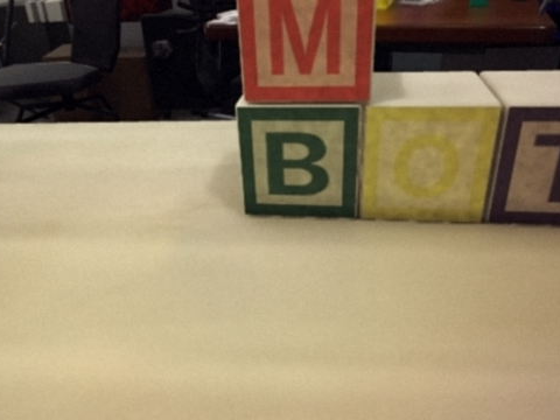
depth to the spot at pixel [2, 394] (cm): 8.0
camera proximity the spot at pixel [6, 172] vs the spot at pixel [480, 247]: spot at pixel [480, 247]
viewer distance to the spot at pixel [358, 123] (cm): 11.4
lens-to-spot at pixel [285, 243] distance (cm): 11.7
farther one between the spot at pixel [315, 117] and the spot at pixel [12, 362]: spot at pixel [315, 117]
